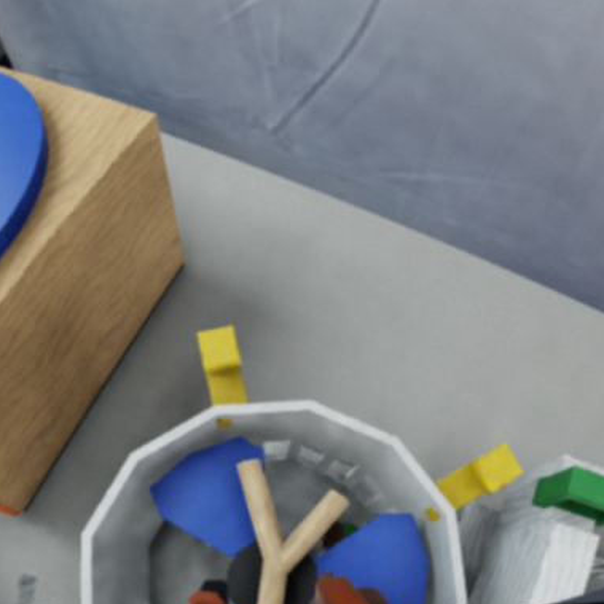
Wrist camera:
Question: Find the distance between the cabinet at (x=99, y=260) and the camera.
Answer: approximately 0.214 metres

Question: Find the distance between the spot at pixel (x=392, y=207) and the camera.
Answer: approximately 0.436 metres

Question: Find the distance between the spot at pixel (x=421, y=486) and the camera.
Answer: approximately 0.164 metres

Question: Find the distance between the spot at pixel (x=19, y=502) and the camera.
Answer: approximately 0.225 metres

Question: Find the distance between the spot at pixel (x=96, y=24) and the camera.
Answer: approximately 0.389 metres

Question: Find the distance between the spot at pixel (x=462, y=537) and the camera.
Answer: approximately 0.196 metres

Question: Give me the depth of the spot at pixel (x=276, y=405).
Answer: approximately 0.172 metres

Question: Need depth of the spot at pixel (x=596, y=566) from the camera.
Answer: approximately 0.222 metres

